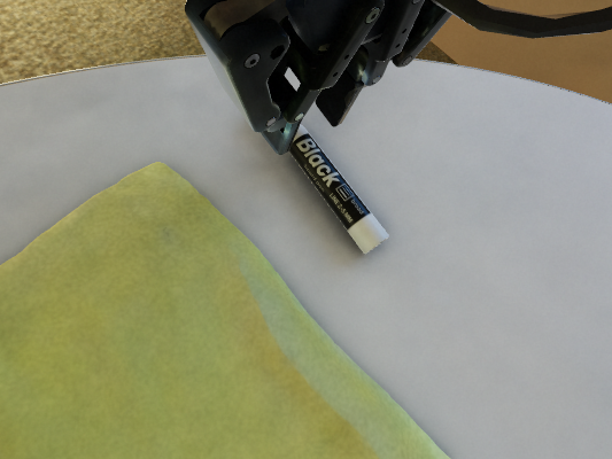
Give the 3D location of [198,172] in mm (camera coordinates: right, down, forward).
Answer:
(-66, -35, 244)

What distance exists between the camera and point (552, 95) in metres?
0.34

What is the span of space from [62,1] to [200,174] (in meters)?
1.22

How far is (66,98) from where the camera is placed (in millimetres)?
242

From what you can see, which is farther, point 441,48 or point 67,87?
point 441,48

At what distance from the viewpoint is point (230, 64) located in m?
0.12

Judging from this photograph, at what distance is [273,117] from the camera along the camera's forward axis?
17.1cm

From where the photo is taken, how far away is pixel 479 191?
288 millimetres

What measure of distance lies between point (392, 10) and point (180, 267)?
15.6 centimetres

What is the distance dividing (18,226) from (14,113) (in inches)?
2.85

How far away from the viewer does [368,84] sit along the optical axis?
0.20 m

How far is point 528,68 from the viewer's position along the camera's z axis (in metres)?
1.23

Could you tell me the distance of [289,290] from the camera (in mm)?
226

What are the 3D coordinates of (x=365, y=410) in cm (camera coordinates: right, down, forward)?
(3.0, 9.2, 20.5)

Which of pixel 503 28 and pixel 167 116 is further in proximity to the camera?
pixel 167 116

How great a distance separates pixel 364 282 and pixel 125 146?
16.5cm

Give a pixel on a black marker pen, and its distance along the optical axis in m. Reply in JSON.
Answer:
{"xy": [364, 239], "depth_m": 0.236}

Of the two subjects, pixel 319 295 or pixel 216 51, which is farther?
pixel 319 295
